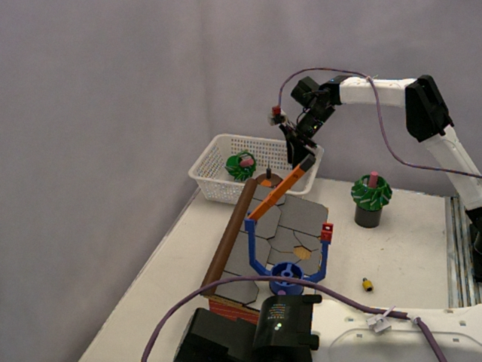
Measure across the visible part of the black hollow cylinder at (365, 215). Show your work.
Real span ≈ 6.7 cm
Edges: (354, 215), (380, 217)
Span in the image = √((380 − 354)² + (217 − 215)²) = 26 px
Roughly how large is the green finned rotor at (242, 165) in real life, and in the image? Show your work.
Real span ≈ 9.4 cm
Edges: (229, 173), (255, 159)
Span in the image = √((255 − 229)² + (173 − 159)²) = 30 px
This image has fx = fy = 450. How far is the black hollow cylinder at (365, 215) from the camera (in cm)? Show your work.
Distance from the camera = focal length × real span / span in the image = 450 × 6.7 / 26 = 116.0 cm
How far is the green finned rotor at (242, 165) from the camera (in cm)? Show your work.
Distance from the camera = focal length × real span / span in the image = 450 × 9.4 / 30 = 141.0 cm
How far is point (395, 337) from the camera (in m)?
0.427
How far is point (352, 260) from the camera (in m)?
1.116
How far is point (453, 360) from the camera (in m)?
0.416
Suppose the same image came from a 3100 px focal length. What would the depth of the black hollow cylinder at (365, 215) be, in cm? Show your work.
Distance from the camera = focal length × real span / span in the image = 3100 × 6.7 / 26 = 798.8 cm
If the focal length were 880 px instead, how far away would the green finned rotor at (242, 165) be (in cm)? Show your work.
Distance from the camera = focal length × real span / span in the image = 880 × 9.4 / 30 = 275.7 cm
